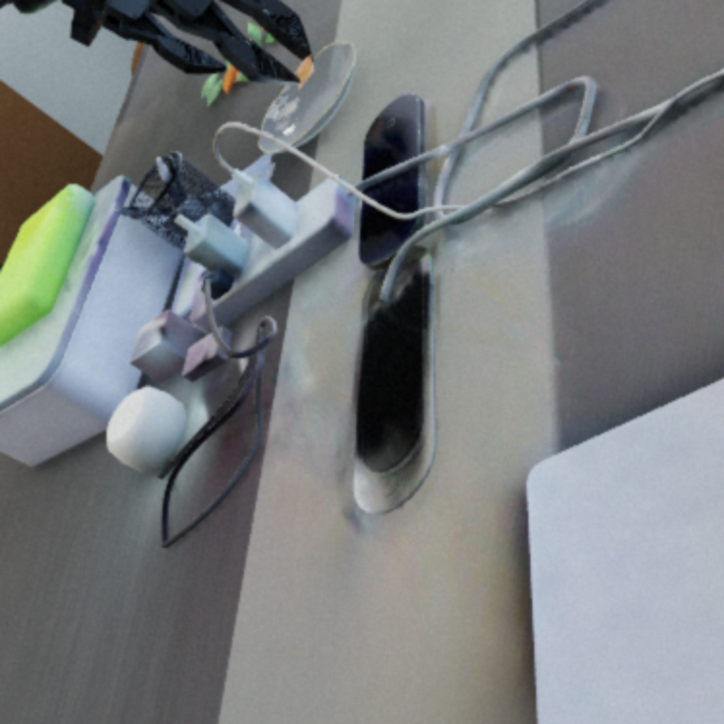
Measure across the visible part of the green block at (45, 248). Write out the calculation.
Real size ≈ 21.0 cm
Opposite edges: (1, 346), (75, 184)
Size in pixels = √((75 − 1)² + (346 − 184)²) = 178 px
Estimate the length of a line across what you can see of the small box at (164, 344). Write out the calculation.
Real size ≈ 7.0 cm
Opposite edges: (145, 373), (182, 317)
Size in pixels = √((182 − 145)² + (373 − 317)²) = 67 px
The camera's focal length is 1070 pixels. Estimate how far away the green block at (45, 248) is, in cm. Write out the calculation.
Depth = focal length × real size / size in pixels = 1070 × 21.0 / 178 = 126.2 cm
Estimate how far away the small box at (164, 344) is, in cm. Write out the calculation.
Depth = focal length × real size / size in pixels = 1070 × 7.0 / 67 = 111.8 cm
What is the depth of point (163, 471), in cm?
101.4
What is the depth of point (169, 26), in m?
1.959
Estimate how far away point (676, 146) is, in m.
0.731
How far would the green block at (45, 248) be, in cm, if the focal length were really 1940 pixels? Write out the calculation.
Depth = focal length × real size / size in pixels = 1940 × 21.0 / 178 = 228.9 cm
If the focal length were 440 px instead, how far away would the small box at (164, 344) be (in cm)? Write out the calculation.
Depth = focal length × real size / size in pixels = 440 × 7.0 / 67 = 46.0 cm
